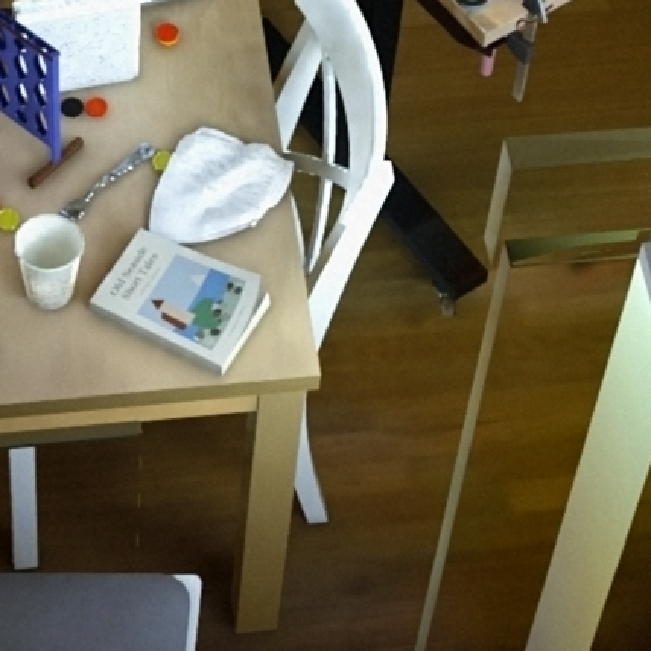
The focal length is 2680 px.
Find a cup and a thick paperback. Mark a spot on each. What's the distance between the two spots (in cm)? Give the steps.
Cup: pixel (47, 236), depth: about 349.0 cm
Thick paperback: pixel (152, 269), depth: about 352.6 cm
Offset in the image plane: about 14.1 cm
Depth offset = 352.6 - 349.0 = 3.6 cm
Total distance = sqrt(offset in the image plane^2 + depth offset^2) = sqrt(14.1^2 + 3.6^2) = 14.6 cm
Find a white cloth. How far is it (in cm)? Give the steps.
Position in the image: (215, 166)
Edges: (161, 176), (269, 208)
Size in the image = sqrt((269 - 161)^2 + (208 - 176)^2) = 113 px
Real size: about 15.9 cm
Distance = focal length * real size / size in the image = 2680 * 15.9 / 113 = 377.1 cm
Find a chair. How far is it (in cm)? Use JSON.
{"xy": [335, 14], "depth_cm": 368.1}
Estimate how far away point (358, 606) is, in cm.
410.7
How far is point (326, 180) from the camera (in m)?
3.755
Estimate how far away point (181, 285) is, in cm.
351.4
